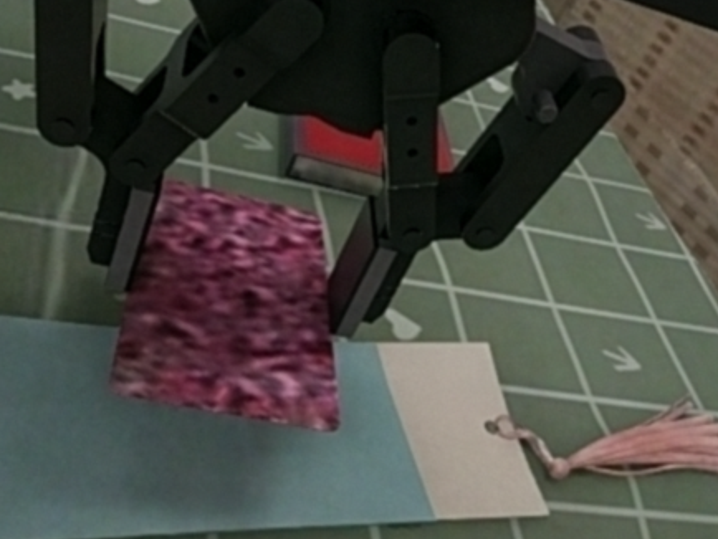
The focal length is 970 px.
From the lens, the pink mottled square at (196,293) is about 268 mm away.
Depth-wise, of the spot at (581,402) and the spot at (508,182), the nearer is the spot at (508,182).
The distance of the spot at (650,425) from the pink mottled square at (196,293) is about 177 mm.
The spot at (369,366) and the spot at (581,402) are 84 mm apart.
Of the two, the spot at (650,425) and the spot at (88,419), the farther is the spot at (650,425).
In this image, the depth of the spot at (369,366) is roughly 328 mm.
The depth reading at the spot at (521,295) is 390 mm.
